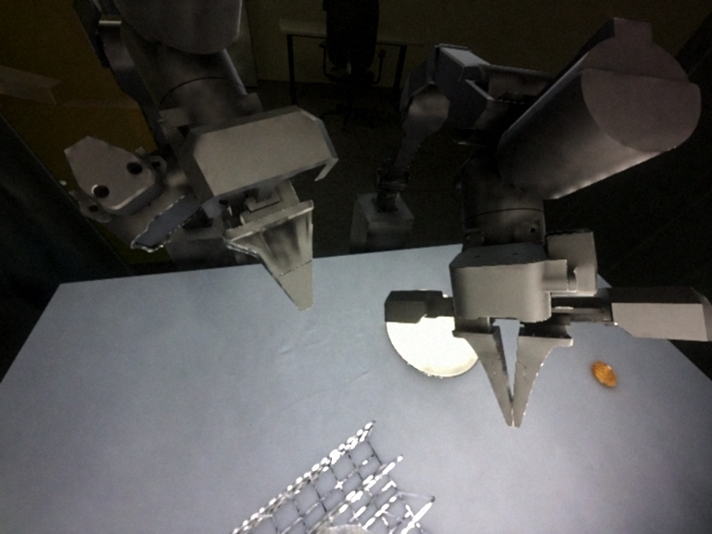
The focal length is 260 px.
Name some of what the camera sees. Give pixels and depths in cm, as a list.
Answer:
- silver wire rack (355, 497): 25.1 cm

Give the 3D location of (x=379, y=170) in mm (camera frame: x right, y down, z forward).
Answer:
(61, -250, 678)

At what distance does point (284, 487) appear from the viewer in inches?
13.47

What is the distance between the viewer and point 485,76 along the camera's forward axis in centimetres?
19.3

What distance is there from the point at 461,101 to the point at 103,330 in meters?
0.622

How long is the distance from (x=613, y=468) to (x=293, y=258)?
1.876 feet

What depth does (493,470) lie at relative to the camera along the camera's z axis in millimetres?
378

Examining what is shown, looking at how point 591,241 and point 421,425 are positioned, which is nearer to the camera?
point 591,241

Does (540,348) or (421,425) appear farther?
(421,425)

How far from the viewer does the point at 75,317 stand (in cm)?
46.1

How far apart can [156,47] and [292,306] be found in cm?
42.6

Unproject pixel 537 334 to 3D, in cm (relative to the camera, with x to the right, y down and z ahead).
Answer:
(12.5, 4.6, 18.0)

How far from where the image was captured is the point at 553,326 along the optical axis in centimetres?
17.6

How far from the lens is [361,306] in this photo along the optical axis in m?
0.539

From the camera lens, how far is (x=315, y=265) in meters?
0.599

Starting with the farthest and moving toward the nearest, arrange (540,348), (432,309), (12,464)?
1. (12,464)
2. (432,309)
3. (540,348)

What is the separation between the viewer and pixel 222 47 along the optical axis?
5.54 inches

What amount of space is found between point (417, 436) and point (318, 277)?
1.125ft
